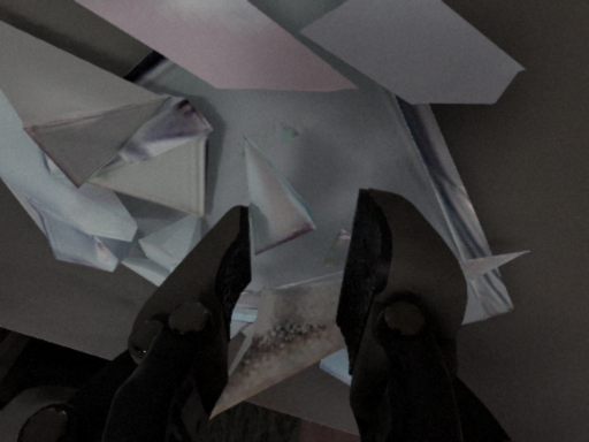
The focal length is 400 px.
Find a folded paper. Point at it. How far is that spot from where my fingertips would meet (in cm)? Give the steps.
Where the fingertips would meet: pixel (300, 215), depth ≈ 13.2 cm
Folded paper: pixel (267, 200), depth ≈ 11.8 cm
Forward = object depth - fingertip depth = 11.8 - 13.2 = -1.4 cm
Right of the fingertips ≈ -1.0 cm
Down from the fingertips ≈ -0.4 cm
Total distance = √(forward² + right² + down²) = √((-1.4)² + (-1.0)² + (-0.4)²) = 1.8 cm
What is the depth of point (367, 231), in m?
0.099
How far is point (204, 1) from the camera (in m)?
0.097
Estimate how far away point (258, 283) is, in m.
0.225
